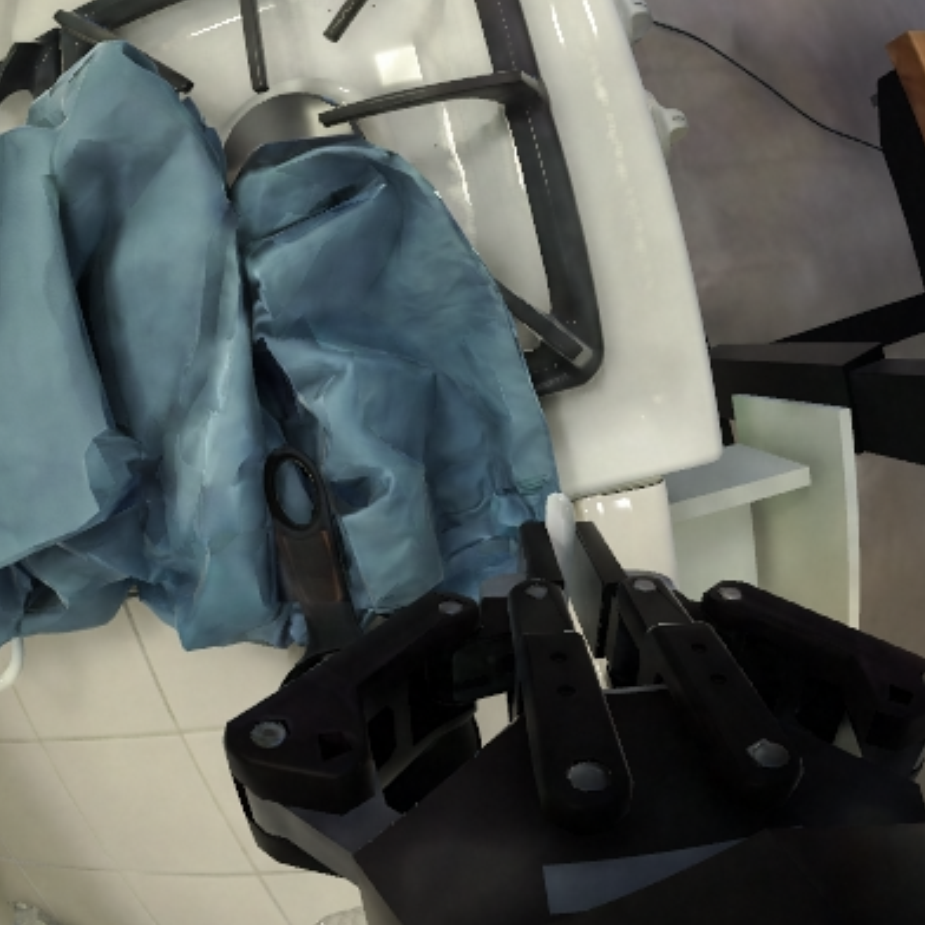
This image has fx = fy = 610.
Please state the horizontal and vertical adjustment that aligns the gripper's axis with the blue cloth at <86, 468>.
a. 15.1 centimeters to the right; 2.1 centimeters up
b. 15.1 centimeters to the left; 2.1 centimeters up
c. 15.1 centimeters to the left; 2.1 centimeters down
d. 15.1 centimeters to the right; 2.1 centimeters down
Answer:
b
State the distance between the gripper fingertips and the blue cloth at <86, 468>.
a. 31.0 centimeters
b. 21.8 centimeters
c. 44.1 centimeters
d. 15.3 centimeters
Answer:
d
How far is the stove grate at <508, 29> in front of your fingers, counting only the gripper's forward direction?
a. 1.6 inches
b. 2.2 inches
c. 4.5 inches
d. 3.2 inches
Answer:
c
